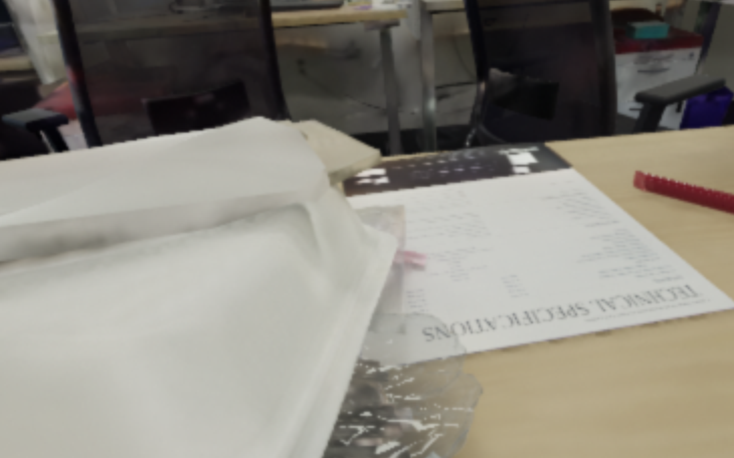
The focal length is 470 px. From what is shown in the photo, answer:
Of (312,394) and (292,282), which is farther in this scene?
(292,282)

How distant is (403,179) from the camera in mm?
444

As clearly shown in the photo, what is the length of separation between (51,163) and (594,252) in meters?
0.311

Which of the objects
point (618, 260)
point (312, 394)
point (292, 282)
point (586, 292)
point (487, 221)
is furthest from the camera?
point (487, 221)

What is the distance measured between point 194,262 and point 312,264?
0.047m

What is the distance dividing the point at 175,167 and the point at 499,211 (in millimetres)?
240

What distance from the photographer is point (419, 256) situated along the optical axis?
0.319 m

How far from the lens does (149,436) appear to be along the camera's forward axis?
0.392ft

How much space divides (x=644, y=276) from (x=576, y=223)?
74 mm

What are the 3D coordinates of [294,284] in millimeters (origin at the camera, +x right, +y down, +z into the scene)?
(-26, 22, 181)

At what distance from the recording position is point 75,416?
0.403ft

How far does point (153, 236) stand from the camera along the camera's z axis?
0.614 ft

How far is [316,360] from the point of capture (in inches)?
6.57

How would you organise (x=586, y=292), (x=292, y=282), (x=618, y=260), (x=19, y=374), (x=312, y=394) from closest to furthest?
(x=19, y=374) < (x=312, y=394) < (x=292, y=282) < (x=586, y=292) < (x=618, y=260)

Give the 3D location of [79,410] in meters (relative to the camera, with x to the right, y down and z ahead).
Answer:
(-0.072, 0.047, 0.123)

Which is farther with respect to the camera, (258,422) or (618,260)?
(618,260)

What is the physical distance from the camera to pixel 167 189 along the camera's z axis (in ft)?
0.662

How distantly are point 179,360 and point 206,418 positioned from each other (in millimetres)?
17

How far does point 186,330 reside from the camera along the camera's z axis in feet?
0.427

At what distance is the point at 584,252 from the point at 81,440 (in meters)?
0.290

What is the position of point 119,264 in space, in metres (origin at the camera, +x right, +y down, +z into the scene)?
(-0.085, 0.014, 0.175)

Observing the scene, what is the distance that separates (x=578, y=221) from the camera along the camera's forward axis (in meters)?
0.343
